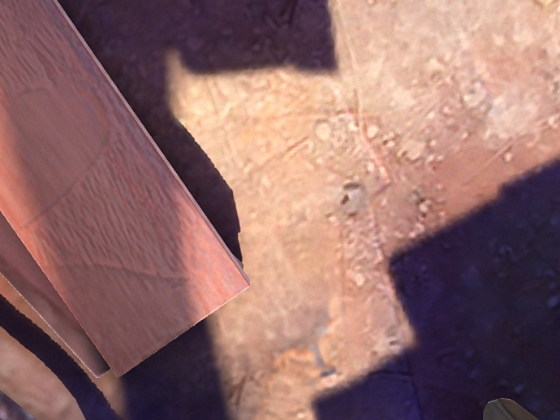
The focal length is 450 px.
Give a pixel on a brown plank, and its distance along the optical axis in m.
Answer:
(133,206), 0.175 m

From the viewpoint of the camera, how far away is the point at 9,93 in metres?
0.174

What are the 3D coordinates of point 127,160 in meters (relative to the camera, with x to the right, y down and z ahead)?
(-0.059, -0.019, 0.176)

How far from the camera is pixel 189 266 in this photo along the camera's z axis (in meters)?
0.176

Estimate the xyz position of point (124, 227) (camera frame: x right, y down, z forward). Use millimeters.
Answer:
(-60, 7, 175)

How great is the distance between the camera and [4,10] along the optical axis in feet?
0.576

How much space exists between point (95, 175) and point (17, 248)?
0.051 metres

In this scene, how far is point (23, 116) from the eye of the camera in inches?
6.87

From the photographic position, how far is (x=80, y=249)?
174 millimetres

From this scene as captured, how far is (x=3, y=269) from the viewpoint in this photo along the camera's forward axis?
0.190m

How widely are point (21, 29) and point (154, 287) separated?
11.1cm

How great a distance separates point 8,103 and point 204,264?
3.80 inches

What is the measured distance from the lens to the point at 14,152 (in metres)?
0.174

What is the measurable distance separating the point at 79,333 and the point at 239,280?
2.91 inches

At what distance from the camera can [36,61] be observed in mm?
175
